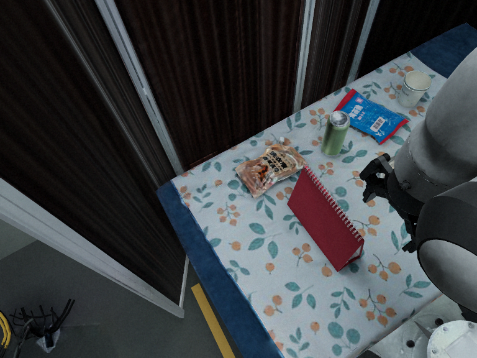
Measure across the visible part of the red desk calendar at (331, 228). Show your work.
True span ≈ 23.0 cm
Opposite edges: (296, 182), (355, 260)
Apparent span = √((355 - 296)² + (260 - 182)²) = 98 px
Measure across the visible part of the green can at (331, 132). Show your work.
True span ≈ 5.3 cm
Opposite edges: (324, 130), (345, 136)
Apparent span = √((345 - 324)² + (136 - 130)²) = 22 px
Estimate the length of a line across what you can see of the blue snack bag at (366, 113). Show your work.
True span ≈ 18.0 cm
Opposite edges: (342, 98), (395, 132)
Apparent span = √((395 - 342)² + (132 - 98)²) = 63 px
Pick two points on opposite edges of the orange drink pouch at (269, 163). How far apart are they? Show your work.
True span ≈ 8.8 cm
Opposite edges: (263, 154), (280, 180)
Apparent span = √((280 - 263)² + (180 - 154)²) = 31 px
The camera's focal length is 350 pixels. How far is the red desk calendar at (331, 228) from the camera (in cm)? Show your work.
Depth = focal length × true span / apparent span = 350 × 23.0 / 98 = 82.1 cm
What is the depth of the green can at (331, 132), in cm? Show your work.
Depth = focal length × true span / apparent span = 350 × 5.3 / 22 = 84.3 cm
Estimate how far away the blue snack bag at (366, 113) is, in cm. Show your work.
Depth = focal length × true span / apparent span = 350 × 18.0 / 63 = 100.0 cm
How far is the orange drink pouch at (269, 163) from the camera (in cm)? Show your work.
Depth = focal length × true span / apparent span = 350 × 8.8 / 31 = 99.4 cm
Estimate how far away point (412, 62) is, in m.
1.102
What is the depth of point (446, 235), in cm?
24.1
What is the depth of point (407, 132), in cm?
98.3
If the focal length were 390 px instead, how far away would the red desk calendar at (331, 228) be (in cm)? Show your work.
Depth = focal length × true span / apparent span = 390 × 23.0 / 98 = 91.5 cm
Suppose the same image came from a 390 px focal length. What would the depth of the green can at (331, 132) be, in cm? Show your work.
Depth = focal length × true span / apparent span = 390 × 5.3 / 22 = 94.0 cm
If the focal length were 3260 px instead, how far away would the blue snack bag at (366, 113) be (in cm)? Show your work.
Depth = focal length × true span / apparent span = 3260 × 18.0 / 63 = 931.4 cm
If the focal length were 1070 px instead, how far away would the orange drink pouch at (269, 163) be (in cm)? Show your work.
Depth = focal length × true span / apparent span = 1070 × 8.8 / 31 = 303.7 cm
